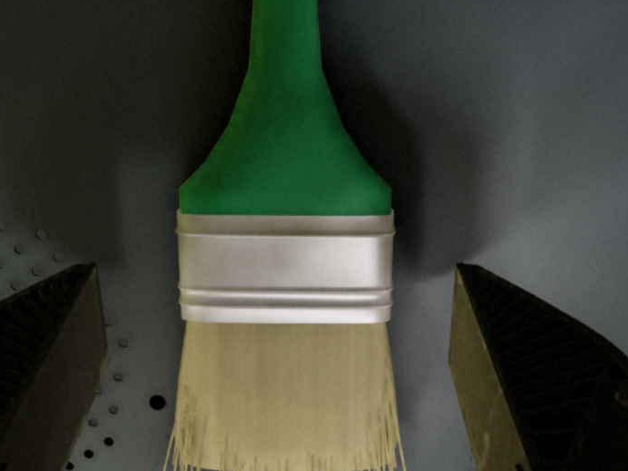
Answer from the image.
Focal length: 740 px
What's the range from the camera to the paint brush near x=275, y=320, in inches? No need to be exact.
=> 7 inches
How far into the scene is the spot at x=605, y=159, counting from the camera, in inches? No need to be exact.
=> 7 inches
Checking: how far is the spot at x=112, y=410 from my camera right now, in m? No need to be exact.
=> 0.33 meters
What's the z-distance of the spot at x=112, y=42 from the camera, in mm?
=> 177 millimeters
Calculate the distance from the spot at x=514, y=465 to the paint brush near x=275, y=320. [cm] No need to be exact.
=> 8 centimeters
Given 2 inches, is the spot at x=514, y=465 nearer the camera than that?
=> No
